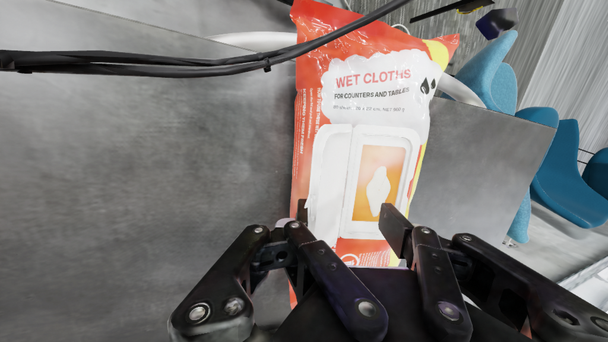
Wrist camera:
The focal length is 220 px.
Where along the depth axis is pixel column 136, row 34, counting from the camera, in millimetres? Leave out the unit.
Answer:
144
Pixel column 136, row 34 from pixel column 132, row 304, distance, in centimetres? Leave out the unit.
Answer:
22.7
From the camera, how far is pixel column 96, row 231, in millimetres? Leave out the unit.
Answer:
171
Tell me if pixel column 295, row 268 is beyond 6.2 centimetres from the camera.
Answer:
Yes
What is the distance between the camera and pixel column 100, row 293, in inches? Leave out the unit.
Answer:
7.4
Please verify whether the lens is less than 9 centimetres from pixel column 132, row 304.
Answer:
No
